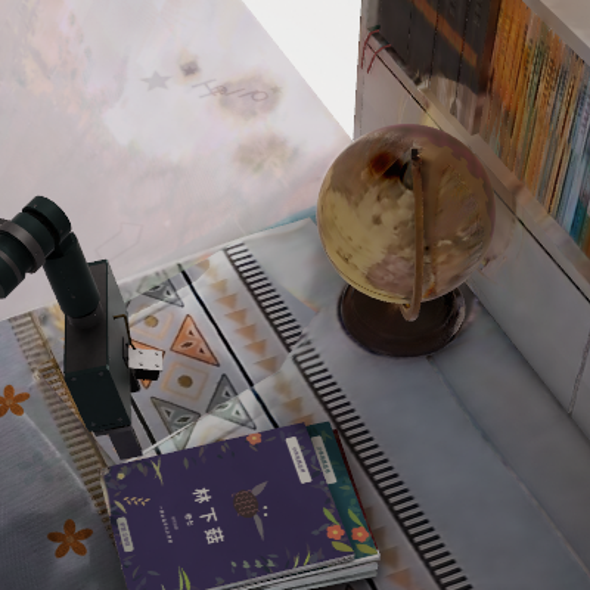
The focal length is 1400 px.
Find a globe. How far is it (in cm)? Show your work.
Location: (415, 224)
Opposite edges: (317, 210), (479, 265)
Span in pixels = √((479 − 317)² + (265 − 210)²) = 171 px
Actual span ≈ 18.2 cm
Depth = focal length × actual span ÷ span in pixels = 1400 × 18.2 ÷ 171 = 149.0 cm
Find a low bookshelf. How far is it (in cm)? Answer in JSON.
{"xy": [518, 275], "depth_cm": 156.8}
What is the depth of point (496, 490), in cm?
150.0
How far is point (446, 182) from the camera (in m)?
1.456
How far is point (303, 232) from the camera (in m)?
1.757
